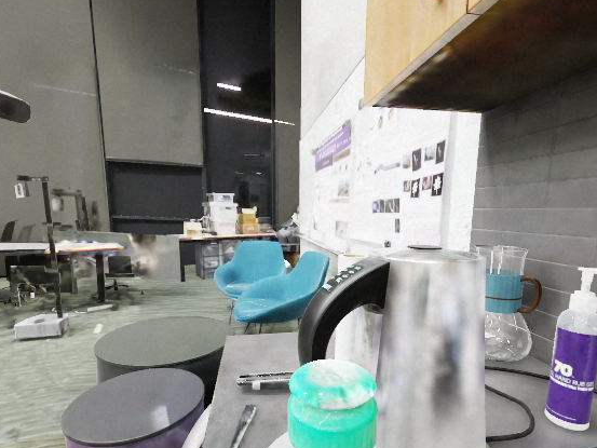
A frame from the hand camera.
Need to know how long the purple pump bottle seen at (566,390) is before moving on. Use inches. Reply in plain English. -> Lengthwise, the purple pump bottle seen at (566,390) comes in at around 6.1 in.
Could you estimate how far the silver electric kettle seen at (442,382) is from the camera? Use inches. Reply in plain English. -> The silver electric kettle seen at (442,382) is at a depth of 12.2 in.
